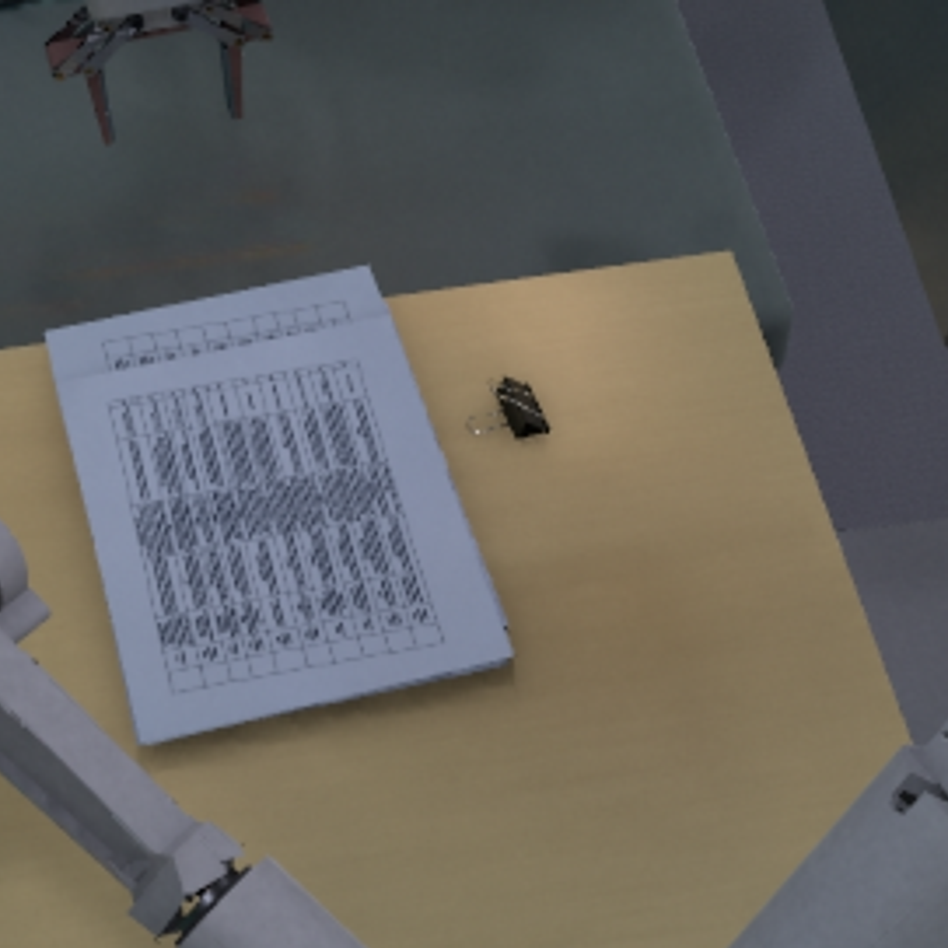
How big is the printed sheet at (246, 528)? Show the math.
True size ≈ 21.5 cm
Edges: (98, 563), (447, 482)
Size in pixels = sqrt((447 - 98)^2 + (563 - 482)^2) = 358 px
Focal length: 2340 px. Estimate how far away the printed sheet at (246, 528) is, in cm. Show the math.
Depth = focal length * true size / size in pixels = 2340 * 21.5 / 358 = 140.5 cm
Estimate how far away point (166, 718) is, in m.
1.317
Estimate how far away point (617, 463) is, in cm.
145.8
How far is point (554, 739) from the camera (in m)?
1.332
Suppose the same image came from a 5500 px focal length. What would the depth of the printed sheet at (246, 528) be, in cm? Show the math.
Depth = focal length * true size / size in pixels = 5500 * 21.5 / 358 = 330.3 cm
